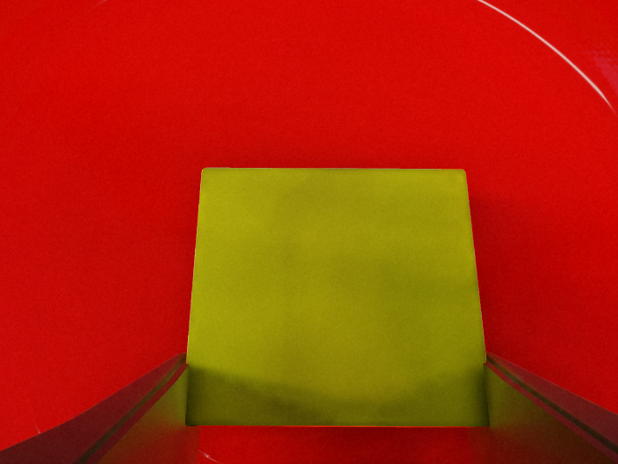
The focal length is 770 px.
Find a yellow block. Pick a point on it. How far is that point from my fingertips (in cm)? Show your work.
Where the fingertips would meet: pixel (325, 374), depth ≈ 11.3 cm
Yellow block: pixel (303, 269), depth ≈ 10.9 cm
Forward = object depth - fingertip depth = 10.9 - 11.3 = -0.4 cm
Right of the fingertips ≈ -0.3 cm
Down from the fingertips ≈ -1.6 cm
Distance = √(forward² + right² + down²) = √((-0.4)² + (-0.3)² + (-1.6)²) = 1.7 cm
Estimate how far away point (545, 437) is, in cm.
7.8
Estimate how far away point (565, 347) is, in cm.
15.5
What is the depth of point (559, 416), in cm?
7.6
